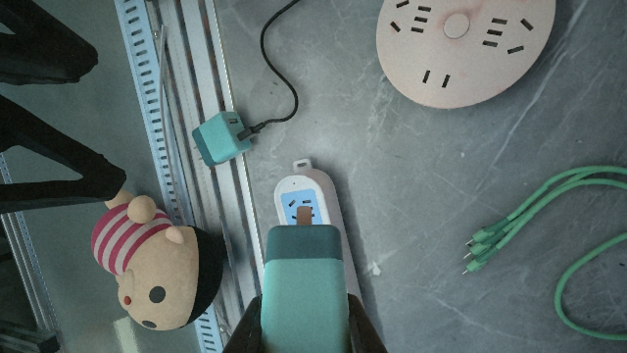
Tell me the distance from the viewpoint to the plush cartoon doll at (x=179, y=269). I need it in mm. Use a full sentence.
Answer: The distance between the lens and the plush cartoon doll at (x=179, y=269) is 265 millimeters.
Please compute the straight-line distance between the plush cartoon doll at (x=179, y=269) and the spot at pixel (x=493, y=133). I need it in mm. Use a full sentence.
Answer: The spot at pixel (x=493, y=133) lies at a distance from the plush cartoon doll at (x=179, y=269) of about 289 millimeters.
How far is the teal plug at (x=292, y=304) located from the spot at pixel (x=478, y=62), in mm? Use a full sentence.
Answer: The teal plug at (x=292, y=304) and the spot at pixel (x=478, y=62) sit about 181 millimeters from each other.
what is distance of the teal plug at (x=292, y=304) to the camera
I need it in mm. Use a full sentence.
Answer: The depth at the teal plug at (x=292, y=304) is 81 millimeters.
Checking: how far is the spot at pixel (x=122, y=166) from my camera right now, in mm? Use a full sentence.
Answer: The camera sees the spot at pixel (x=122, y=166) at a depth of 373 millimeters.
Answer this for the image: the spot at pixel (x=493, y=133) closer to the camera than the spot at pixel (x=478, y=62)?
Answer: no
